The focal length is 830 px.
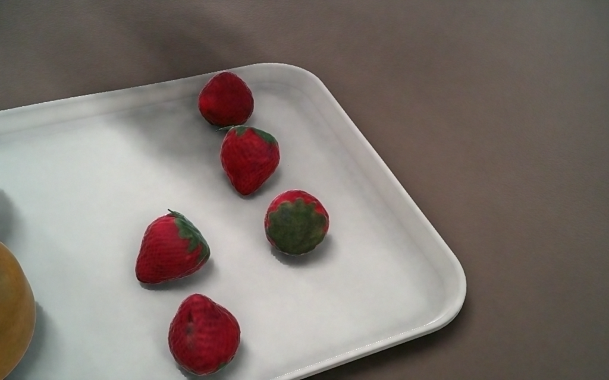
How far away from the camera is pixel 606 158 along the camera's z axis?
49.9 centimetres

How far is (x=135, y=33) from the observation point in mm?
561

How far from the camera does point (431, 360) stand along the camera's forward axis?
38.2 centimetres

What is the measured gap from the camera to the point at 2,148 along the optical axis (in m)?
0.460

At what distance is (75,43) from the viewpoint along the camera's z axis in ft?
1.797

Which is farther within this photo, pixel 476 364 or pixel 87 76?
pixel 87 76

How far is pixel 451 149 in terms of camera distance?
1.625ft

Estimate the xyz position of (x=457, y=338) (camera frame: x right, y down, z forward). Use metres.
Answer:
(0.072, 0.070, 0.392)

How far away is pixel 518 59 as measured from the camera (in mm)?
572

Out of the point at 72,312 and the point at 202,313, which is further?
the point at 72,312

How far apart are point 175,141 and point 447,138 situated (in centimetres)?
16.3

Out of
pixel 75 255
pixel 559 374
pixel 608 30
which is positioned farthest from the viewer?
pixel 608 30

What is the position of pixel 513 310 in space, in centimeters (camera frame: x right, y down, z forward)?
(10.3, 5.9, 40.8)

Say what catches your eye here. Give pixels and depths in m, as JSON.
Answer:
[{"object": "red strawberry", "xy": [225, 108], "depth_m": 0.471}]

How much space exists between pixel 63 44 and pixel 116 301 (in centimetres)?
22.7

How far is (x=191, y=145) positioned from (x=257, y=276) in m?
0.105

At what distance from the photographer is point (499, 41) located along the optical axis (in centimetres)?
58.7

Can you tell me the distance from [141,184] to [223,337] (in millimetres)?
130
